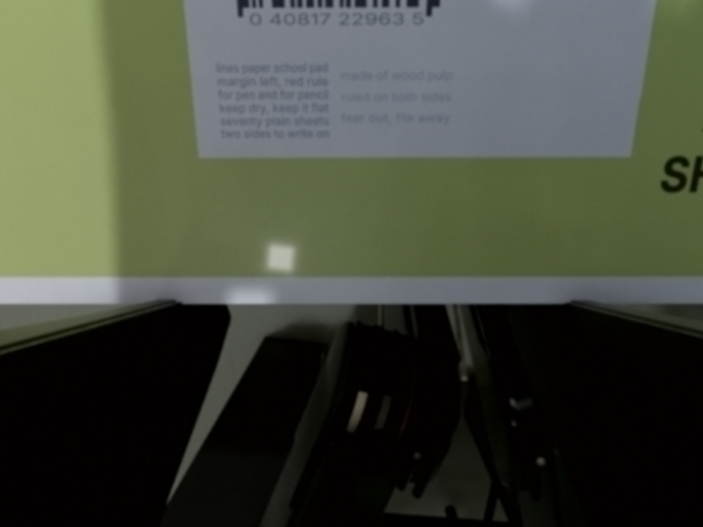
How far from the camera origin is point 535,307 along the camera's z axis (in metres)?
0.084

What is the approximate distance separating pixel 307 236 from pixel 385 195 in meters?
0.016

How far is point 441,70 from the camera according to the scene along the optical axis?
0.207 ft

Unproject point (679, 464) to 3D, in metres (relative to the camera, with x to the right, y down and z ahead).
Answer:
(0.043, 0.026, 0.048)

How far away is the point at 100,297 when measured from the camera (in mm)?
74

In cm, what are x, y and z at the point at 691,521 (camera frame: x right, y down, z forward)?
(4.3, 3.2, 4.7)

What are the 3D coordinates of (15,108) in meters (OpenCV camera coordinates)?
(-0.058, -0.027, 0.066)

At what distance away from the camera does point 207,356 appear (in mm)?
86

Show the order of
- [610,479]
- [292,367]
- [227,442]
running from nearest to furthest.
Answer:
[610,479], [227,442], [292,367]

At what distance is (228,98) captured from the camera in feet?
0.213

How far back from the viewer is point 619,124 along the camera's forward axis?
0.211 feet

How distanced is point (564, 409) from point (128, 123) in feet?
0.319

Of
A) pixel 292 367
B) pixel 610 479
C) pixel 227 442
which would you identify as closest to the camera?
pixel 610 479

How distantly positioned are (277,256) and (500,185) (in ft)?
0.141

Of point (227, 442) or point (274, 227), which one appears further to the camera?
point (227, 442)

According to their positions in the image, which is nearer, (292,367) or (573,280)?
(573,280)

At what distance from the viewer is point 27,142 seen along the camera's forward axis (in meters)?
0.068

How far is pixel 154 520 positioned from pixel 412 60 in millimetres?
91

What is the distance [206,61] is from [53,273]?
49 millimetres

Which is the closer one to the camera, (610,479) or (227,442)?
(610,479)

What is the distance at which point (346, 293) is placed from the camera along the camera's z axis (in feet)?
0.239

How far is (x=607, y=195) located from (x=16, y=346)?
89mm

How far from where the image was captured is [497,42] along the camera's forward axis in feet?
0.203
